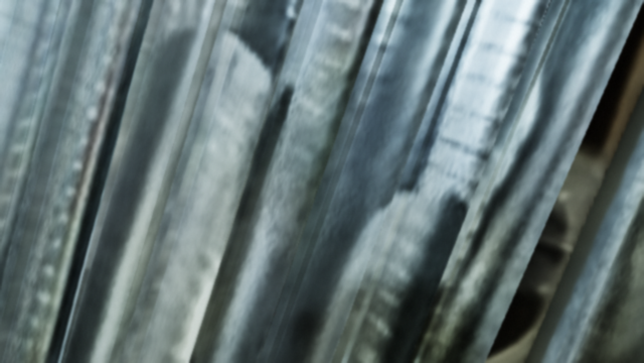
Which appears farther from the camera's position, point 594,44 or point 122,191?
point 122,191

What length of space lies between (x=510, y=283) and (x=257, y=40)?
110 millimetres

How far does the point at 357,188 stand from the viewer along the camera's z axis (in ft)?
0.422

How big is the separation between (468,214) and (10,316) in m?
0.161

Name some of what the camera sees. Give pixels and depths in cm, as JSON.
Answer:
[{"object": "silver moulding", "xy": [232, 116], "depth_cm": 13.1}]

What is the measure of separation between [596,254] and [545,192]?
2.5cm

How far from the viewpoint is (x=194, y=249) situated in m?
0.135

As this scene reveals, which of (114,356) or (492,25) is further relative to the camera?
(114,356)

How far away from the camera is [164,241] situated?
136 mm

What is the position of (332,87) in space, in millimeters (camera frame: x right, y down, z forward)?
(3, -29, 125)

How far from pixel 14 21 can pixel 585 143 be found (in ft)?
0.641

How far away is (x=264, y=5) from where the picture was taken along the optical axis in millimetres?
128

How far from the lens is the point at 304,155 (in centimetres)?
12.8

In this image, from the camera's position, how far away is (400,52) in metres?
0.125

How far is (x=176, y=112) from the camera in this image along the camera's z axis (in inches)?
5.17

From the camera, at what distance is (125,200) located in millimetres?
137

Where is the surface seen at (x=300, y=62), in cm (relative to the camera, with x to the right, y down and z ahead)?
(-0.7, -3.8, 12.9)
